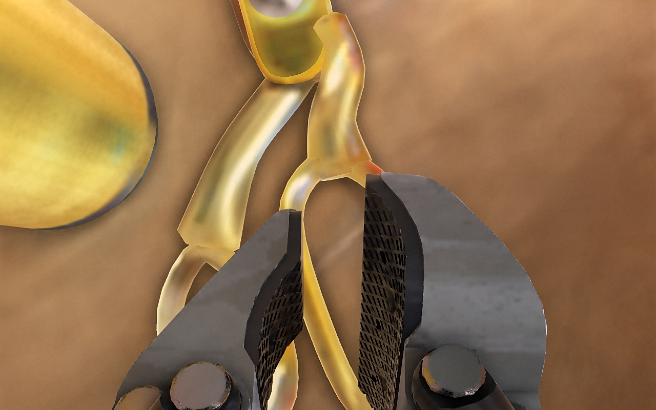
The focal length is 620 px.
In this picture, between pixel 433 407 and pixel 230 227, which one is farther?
pixel 230 227

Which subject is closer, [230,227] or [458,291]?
[458,291]

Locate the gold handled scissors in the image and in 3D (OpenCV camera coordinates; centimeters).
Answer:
(294, 49), at (-0.8, -3.6, 14.4)

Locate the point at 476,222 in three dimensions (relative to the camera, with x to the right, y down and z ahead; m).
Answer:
(0.022, 0.003, 0.091)

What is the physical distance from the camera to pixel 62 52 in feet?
0.328

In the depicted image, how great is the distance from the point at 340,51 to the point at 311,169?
0.092 feet

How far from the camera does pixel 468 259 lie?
0.086 meters

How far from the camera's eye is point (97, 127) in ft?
0.379

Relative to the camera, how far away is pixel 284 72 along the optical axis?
0.144 metres

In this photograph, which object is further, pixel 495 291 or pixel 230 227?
pixel 230 227

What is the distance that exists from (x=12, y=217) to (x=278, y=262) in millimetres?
52

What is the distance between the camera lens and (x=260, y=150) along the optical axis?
0.146 meters

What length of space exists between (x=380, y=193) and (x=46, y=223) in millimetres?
77

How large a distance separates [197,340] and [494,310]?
4.6cm

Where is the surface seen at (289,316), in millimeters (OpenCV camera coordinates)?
(-7, 21, 116)

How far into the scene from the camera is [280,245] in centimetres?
11.3

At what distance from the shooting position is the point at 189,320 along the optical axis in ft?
0.333

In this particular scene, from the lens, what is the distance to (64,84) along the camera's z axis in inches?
3.97
